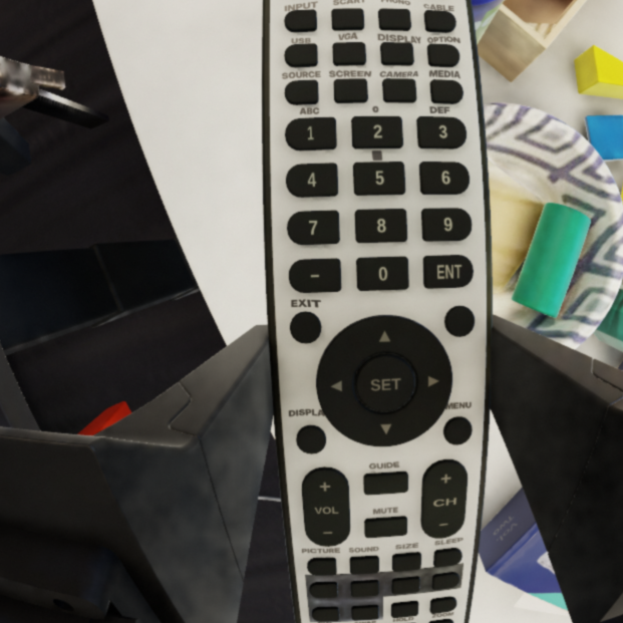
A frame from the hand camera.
For this image, is the camera closer to the remote control located at <418, 443> or not, when compared with the green block located at <556, 257>? Write 1 for yes and 0 for no.
1

Under 60 centimetres from the camera, pixel <218, 241>? Write 1 for yes and 0 for no.
1

Find the real distance, not the image one, between the remote control located at <418, 443> and the green block located at <556, 257>.
~17.7 centimetres

Using depth, how far is pixel <115, 185> from pixel <193, 310>?
~36.8 centimetres

I need to know which of pixel <497, 282> and pixel <115, 185> is farther from the camera.
Pixel <115, 185>

Less than 17 centimetres between the lens and pixel <206, 36>? Write 1 for yes and 0 for no.
0

Quick one: pixel <542, 168> or pixel <193, 310>, which is farther out from the camera?
Pixel <193, 310>

How far is pixel <608, 323> from me, looking through this camera?
~23.6 centimetres

